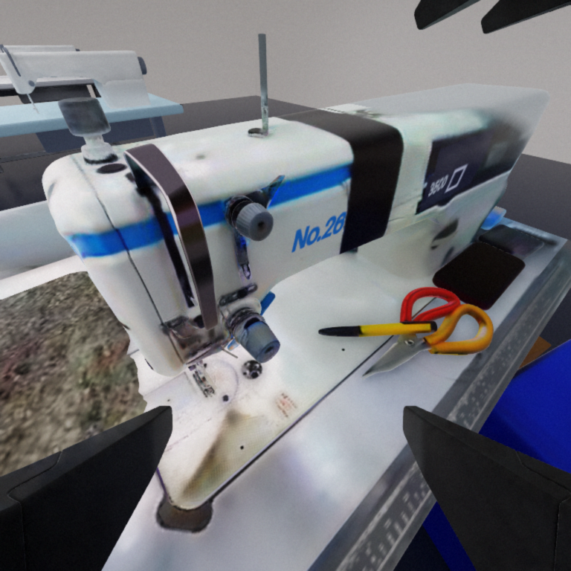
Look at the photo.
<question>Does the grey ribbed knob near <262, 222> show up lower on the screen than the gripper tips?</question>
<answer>No</answer>
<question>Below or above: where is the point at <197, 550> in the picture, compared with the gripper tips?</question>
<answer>Below</answer>
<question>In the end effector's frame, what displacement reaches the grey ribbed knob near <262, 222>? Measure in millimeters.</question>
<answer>Left: 11 millimetres, then up: 78 millimetres, then forward: 31 millimetres</answer>
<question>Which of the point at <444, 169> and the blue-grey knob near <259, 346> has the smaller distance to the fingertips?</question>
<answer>The blue-grey knob near <259, 346></answer>
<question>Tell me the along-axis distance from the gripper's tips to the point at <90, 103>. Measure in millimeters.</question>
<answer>~30 millimetres</answer>
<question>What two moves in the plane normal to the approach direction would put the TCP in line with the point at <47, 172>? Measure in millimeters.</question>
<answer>Left: 125 millimetres, then up: 106 millimetres</answer>
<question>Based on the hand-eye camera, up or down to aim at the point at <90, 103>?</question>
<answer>Up</answer>
